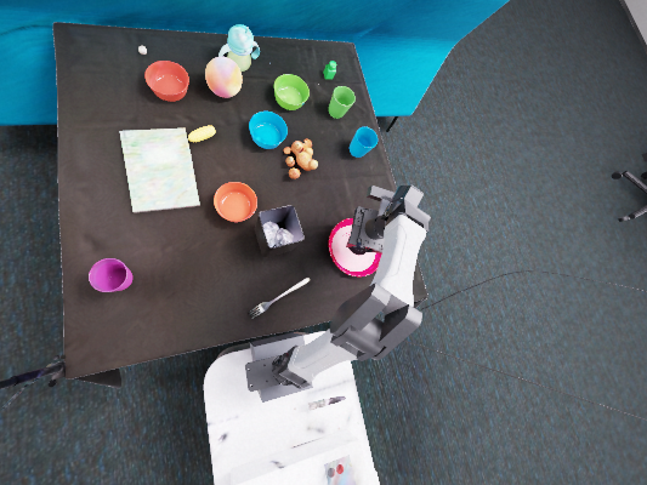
What's the depth to the blue cup at 364,141?
39.4 inches

Q: distance between the red bowl at 166,86 and the black bin at 288,212?
21.5 inches

Is the spot at 397,257 in excess of 30 inches from the lens? True or false?
False

From where this photo was taken, how far away is the sippy cup at 243,63?
36.0 inches

depth from camera for the black bin at 288,212
31.3 inches

Can you tell if the red bowl at 166,86 is more than 50 inches away from the camera? True or false?
False

Of the spot at 563,346 and the spot at 245,103, which lies nearer to the camera?
The spot at 245,103

